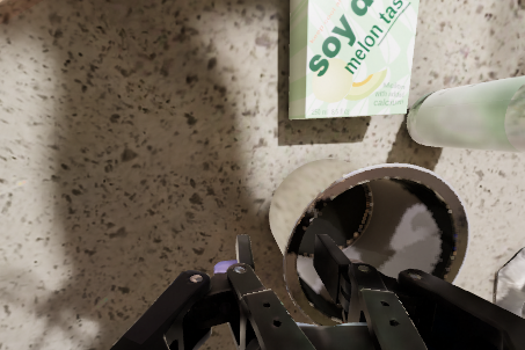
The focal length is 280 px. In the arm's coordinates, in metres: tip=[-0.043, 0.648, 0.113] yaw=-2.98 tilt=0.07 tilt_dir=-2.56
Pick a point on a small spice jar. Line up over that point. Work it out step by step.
Small spice jar: pixel (475, 123)
Where the gripper would land: (261, 216)
Gap right in the picture ~ 0.110 m
Gap up in the picture ~ 0.072 m
Picture right, in the arm's axes = (cos(yaw), sin(yaw)) = (cos(-2.98), sin(-2.98)) = (-0.987, -0.161)
Picture up, in the arm's axes = (-sin(yaw), cos(yaw)) = (0.161, -0.987)
Move = gap right * picture right + gap up * picture up = 0.110 * (-0.987, -0.161) + 0.072 * (0.161, -0.987) = (-0.097, -0.089) m
Target = tip + move = (-0.043, 0.648) + (-0.097, -0.089) = (-0.140, 0.559) m
Length of the move = sqrt((-0.097)**2 + (-0.089)**2) = 0.132 m
Lined up already (within 0.02 m)? 0.132 >= 0.02, so no
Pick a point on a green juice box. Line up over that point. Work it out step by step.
Green juice box: pixel (372, 44)
Where the gripper would land: (261, 216)
Gap right in the picture ~ 0.056 m
Gap up in the picture ~ 0.118 m
Picture right, in the arm's axes = (cos(yaw), sin(yaw)) = (cos(-2.98), sin(-2.98)) = (-0.987, -0.161)
Picture up, in the arm's axes = (-sin(yaw), cos(yaw)) = (0.161, -0.987)
Move = gap right * picture right + gap up * picture up = 0.056 * (-0.987, -0.161) + 0.118 * (0.161, -0.987) = (-0.036, -0.125) m
Target = tip + move = (-0.043, 0.648) + (-0.036, -0.125) = (-0.079, 0.523) m
Length of the move = sqrt((-0.036)**2 + (-0.125)**2) = 0.130 m
Lined up already (within 0.02 m)? 0.130 >= 0.02, so no
